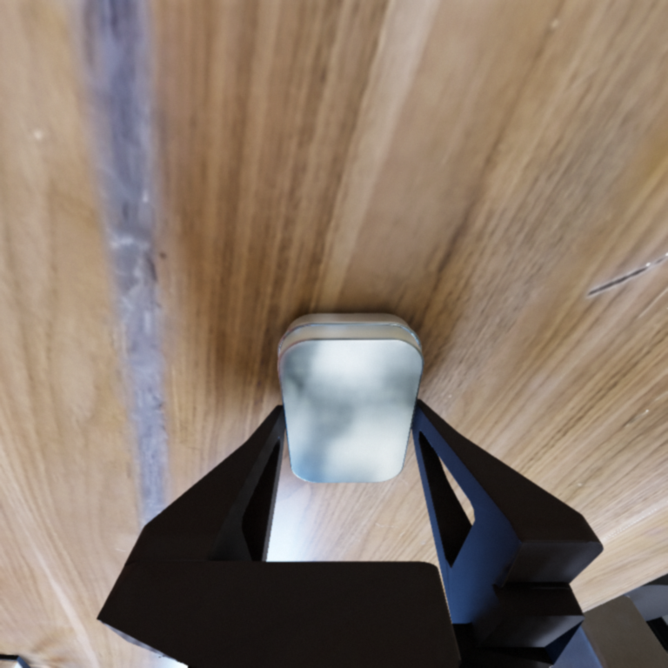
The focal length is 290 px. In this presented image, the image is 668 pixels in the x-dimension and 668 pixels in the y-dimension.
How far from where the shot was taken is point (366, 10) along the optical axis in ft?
0.267

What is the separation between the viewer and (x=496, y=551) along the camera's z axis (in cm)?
7.5

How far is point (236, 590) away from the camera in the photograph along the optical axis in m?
0.061

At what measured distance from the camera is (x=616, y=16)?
0.270ft

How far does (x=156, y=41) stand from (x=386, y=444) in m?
0.170

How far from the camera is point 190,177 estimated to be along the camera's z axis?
0.337 feet

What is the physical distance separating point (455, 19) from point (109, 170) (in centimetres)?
11.8

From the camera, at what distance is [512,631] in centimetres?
7.7

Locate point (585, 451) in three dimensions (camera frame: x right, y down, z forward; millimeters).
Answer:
(157, 74, 183)

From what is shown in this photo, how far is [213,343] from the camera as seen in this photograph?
5.50 inches

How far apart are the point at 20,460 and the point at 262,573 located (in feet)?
0.732

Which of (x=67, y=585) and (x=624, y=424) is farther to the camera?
(x=67, y=585)

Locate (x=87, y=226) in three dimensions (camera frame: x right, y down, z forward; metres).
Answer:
(-0.094, -0.041, 0.112)

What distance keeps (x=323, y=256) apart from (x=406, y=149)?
0.152 ft

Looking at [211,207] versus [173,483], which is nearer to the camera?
[211,207]

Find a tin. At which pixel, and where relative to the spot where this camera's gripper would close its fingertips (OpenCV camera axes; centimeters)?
(345, 377), offset (-0.2, -2.0, -2.2)

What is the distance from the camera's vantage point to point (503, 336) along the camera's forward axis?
0.453 ft

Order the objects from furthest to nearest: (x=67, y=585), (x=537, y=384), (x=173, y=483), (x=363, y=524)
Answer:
(x=67, y=585) → (x=363, y=524) → (x=173, y=483) → (x=537, y=384)
